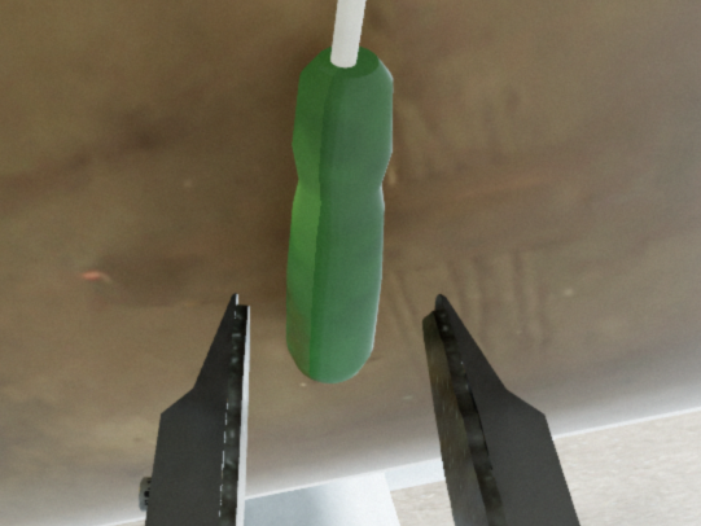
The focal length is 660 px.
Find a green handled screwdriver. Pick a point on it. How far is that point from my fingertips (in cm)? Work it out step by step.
Where the fingertips would meet: at (337, 298), depth ≈ 14.2 cm
Green handled screwdriver: at (337, 310), depth ≈ 15.9 cm
Ahead = object depth - fingertip depth = 15.9 - 14.2 = 1.7 cm
Right of the fingertips ≈ 0.2 cm
Down from the fingertips ≈ 0.4 cm
Total distance = sqrt(ahead^2 + right^2 + down^2) = sqrt(1.7^2 + 0.2^2 + 0.4^2) = 1.8 cm
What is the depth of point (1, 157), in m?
0.154
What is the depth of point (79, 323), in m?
0.199
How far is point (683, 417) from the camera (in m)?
1.240
